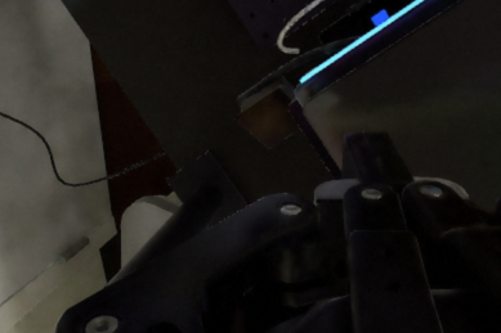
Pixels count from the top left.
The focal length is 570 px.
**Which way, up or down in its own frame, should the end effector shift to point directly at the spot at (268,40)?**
down

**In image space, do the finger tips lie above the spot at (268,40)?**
No

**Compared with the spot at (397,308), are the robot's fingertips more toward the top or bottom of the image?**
Top

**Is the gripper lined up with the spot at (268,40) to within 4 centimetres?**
No

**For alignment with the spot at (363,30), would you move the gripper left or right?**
right

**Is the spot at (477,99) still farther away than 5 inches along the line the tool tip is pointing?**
Yes

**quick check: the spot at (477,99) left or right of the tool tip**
right

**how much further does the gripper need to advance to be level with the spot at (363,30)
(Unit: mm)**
368

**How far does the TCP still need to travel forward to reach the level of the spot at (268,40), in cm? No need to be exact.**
44

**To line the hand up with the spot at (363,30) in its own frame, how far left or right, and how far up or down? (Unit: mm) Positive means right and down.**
(66, 34)

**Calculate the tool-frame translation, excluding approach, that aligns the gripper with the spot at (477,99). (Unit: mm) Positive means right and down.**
(131, 60)

